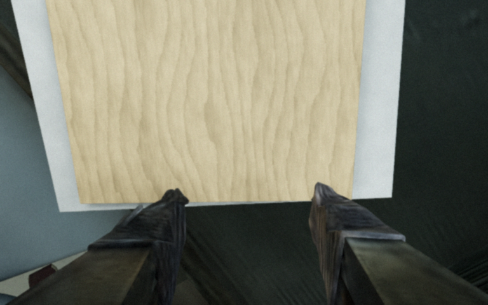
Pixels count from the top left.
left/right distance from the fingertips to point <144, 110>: Left: 3 centimeters
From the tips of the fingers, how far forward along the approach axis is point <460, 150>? 18 centimeters
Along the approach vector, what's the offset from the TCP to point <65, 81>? 3 centimeters
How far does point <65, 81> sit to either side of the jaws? Left: 5 centimeters
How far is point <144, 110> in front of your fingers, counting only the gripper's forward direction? 3 centimeters
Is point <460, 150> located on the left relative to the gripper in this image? No
